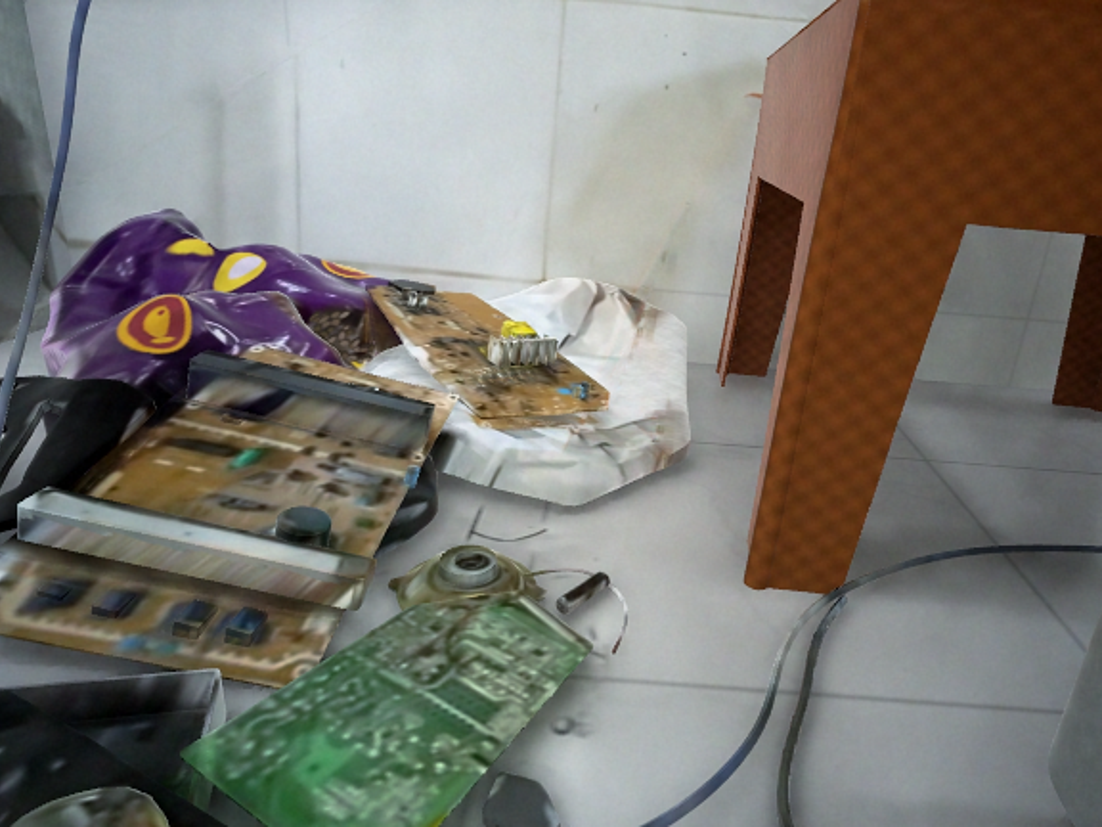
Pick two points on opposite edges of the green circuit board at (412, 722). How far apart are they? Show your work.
Physical span ≈ 18.1 cm
Edges: (257, 821), (567, 625)
Span in pixels = √((567 - 257)² + (821 - 625)²) = 367 px
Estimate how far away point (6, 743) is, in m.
0.293
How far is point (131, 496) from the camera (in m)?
0.470
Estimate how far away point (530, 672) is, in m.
0.393
